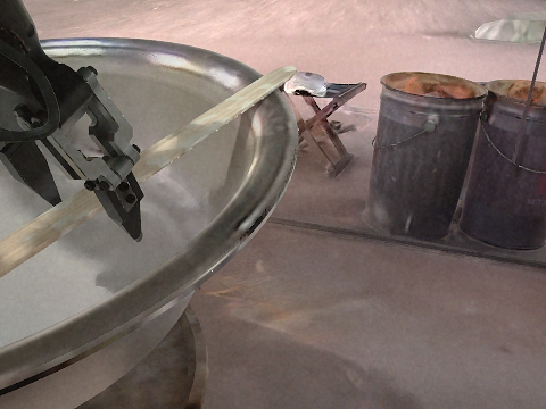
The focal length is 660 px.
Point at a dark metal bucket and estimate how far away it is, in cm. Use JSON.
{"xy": [412, 190], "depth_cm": 194.8}
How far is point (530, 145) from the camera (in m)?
1.85
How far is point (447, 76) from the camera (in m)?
2.06
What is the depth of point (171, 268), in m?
0.34
